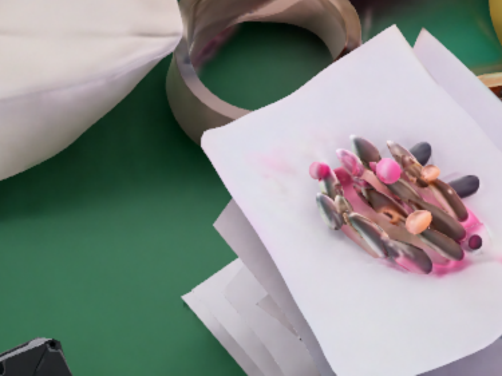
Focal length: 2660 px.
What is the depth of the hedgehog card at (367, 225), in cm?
118.1
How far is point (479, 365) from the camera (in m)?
1.130
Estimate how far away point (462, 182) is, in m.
1.131
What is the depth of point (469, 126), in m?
1.143
